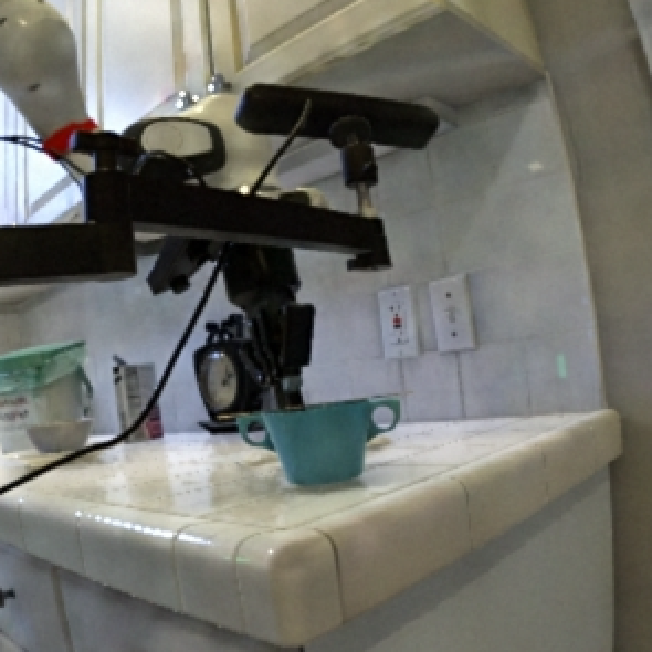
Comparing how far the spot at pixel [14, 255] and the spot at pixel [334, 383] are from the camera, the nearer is the spot at pixel [14, 255].
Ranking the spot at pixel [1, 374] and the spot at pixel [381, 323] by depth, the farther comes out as the spot at pixel [1, 374].
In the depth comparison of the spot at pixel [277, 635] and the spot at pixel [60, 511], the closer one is the spot at pixel [277, 635].
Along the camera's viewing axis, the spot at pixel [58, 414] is 49.3 in out.
